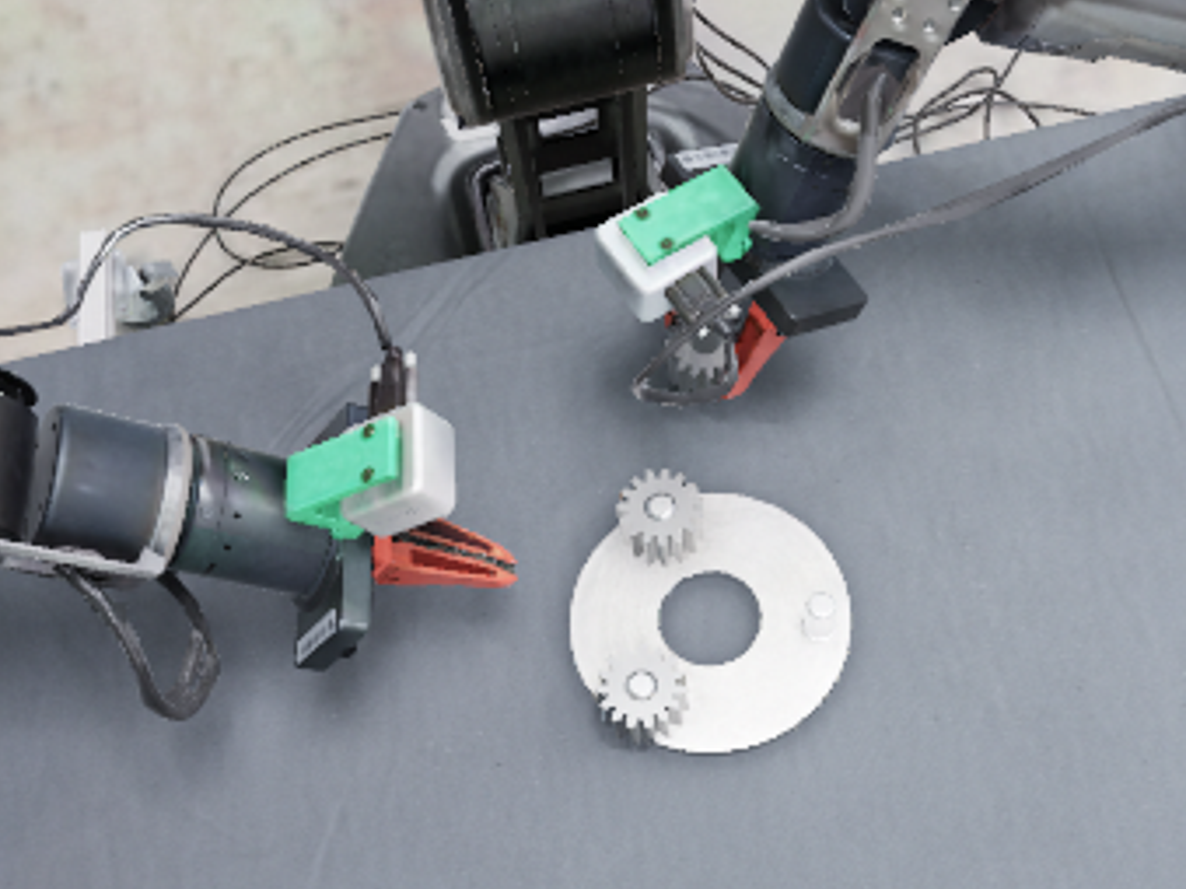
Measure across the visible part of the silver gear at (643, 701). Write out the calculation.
Actual size ≈ 4.3 cm
Edge pixels: (634, 655), (652, 745)
Apparent size = sqrt((652 - 634)^2 + (745 - 655)^2) = 92 px
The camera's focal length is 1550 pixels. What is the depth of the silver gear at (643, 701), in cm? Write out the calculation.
Distance = focal length * actual size / apparent size = 1550 * 4.3 / 92 = 72.4 cm
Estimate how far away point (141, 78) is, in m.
2.08
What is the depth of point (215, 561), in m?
0.62
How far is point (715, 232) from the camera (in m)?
0.69
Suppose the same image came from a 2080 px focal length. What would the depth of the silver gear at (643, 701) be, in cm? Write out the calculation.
Distance = focal length * actual size / apparent size = 2080 * 4.3 / 92 = 97.2 cm
